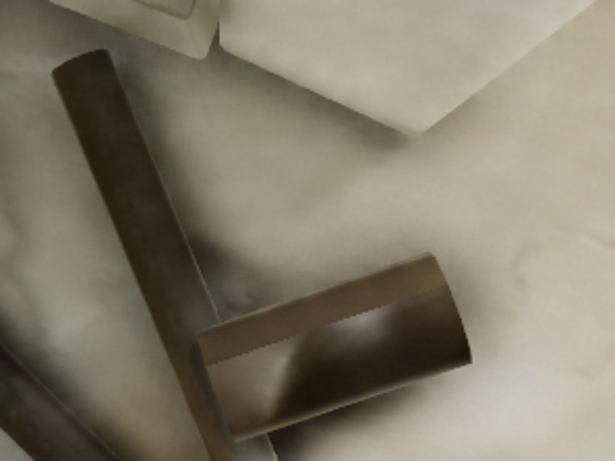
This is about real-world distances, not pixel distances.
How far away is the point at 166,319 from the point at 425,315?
0.085 feet

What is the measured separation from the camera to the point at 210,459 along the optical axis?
15.6cm

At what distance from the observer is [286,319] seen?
0.151m

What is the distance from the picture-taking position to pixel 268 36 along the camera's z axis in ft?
0.464

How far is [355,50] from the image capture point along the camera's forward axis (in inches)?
5.10

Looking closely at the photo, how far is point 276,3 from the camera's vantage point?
4.93 inches

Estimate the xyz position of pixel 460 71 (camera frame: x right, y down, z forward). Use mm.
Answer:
(11, -12, 119)

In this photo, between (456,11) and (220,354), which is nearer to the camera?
(456,11)

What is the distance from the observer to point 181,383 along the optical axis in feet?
0.511

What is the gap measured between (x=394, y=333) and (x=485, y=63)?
0.141 feet

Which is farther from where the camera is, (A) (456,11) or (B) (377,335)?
(B) (377,335)

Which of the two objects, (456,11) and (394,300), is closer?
(456,11)

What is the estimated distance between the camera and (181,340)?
154mm

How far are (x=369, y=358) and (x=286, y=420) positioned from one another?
0.035 feet

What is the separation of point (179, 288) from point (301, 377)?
0.62 inches

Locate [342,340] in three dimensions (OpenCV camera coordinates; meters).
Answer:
(0.003, 0.010, 0.149)

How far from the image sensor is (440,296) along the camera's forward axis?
5.88 inches

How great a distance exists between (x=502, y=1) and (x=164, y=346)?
7.2 cm

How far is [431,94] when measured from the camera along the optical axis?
13.3cm

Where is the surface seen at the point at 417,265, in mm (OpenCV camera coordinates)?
(11, 3, 152)

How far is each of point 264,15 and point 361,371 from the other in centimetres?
3.7
